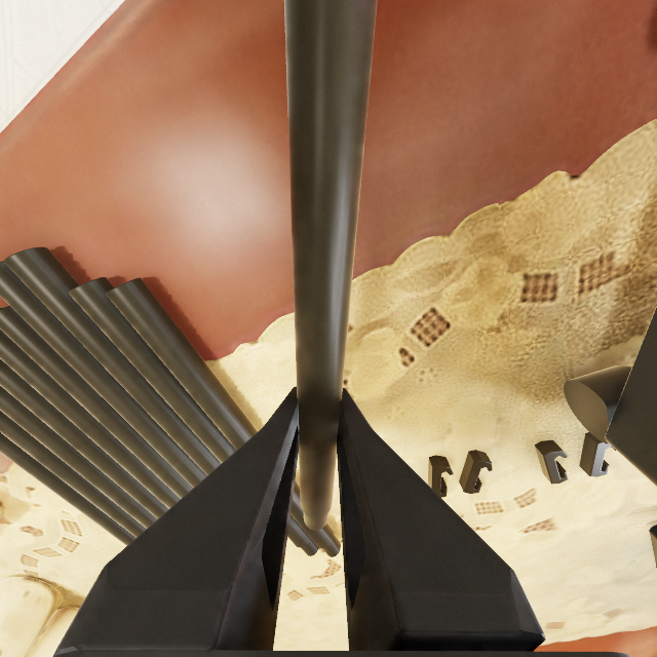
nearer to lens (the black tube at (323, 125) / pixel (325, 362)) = black tube at (323, 125)
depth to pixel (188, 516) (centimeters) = 5
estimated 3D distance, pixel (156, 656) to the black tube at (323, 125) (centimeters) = 8
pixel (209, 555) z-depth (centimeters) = 4
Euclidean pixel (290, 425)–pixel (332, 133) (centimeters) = 7
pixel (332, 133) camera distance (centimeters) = 5
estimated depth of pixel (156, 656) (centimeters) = 3
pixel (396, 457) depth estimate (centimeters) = 6
